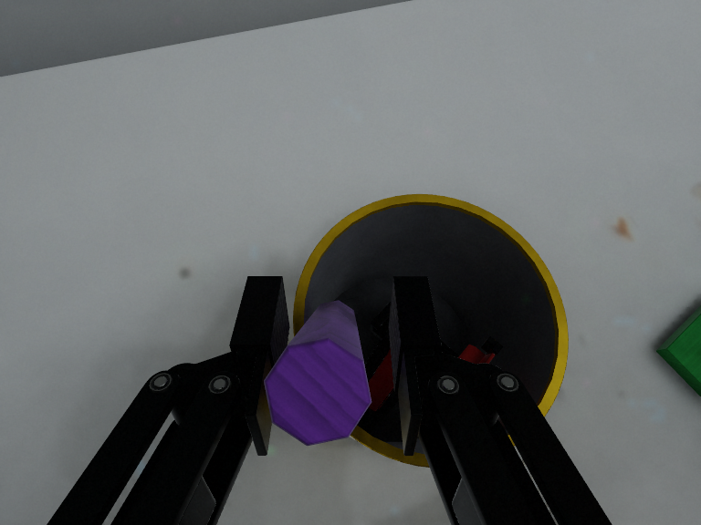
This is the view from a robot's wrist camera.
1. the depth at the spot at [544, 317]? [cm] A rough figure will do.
13 centimetres
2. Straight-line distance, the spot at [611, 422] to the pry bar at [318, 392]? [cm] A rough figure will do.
18 centimetres
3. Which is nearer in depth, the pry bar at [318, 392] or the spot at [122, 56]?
the pry bar at [318, 392]
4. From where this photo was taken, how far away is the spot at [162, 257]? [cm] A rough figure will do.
20 centimetres
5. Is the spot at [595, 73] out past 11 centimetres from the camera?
yes
